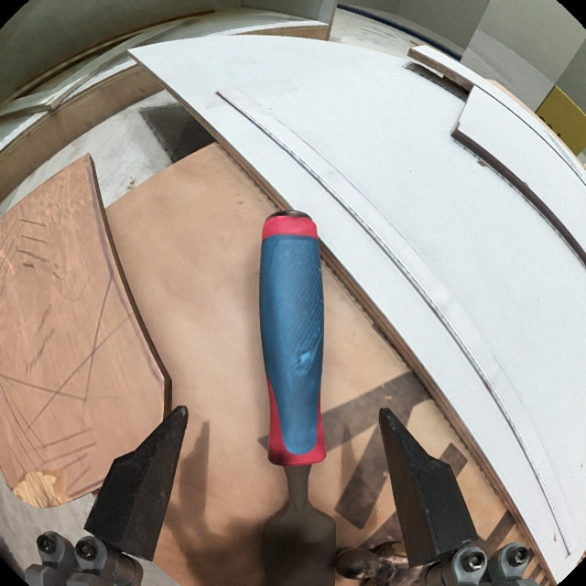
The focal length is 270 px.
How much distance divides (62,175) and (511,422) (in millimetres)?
416

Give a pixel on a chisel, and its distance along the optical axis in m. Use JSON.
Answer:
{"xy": [289, 379], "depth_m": 0.122}

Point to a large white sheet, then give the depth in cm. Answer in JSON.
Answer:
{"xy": [413, 158], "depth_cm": 21.5}

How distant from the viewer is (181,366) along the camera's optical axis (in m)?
0.14

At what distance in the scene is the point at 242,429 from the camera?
0.13 m

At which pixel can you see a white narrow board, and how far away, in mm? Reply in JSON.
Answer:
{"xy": [420, 54], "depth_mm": 303}

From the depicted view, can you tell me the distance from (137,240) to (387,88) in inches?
13.92

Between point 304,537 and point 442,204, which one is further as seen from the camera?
point 442,204

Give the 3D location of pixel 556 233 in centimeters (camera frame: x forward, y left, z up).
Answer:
(22.5, -33.7, 7.7)

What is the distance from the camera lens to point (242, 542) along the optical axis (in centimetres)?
10.6

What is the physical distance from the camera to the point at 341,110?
0.761 feet

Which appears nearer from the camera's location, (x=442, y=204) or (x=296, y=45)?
(x=442, y=204)

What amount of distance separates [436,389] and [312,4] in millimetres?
1129

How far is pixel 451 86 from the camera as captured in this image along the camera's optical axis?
347 mm

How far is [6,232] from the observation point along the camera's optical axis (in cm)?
14.0

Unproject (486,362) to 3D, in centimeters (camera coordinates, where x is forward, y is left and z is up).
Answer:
(14.7, -13.0, -4.7)

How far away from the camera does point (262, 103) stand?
0.22 meters

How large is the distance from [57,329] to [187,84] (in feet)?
0.93

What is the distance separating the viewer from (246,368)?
146 mm

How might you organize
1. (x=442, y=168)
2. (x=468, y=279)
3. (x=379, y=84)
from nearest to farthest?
(x=468, y=279)
(x=442, y=168)
(x=379, y=84)
